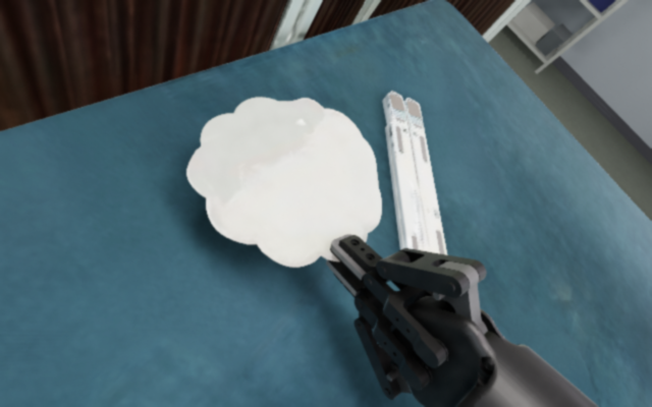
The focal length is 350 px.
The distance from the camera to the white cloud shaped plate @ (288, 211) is 0.269 metres.
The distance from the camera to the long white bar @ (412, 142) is 0.475 metres.
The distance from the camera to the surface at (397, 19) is 0.652 metres.
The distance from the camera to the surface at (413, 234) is 0.398 metres.
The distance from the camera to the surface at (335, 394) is 0.295 metres.
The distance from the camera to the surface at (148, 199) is 0.299 metres.
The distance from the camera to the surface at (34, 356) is 0.223 metres.
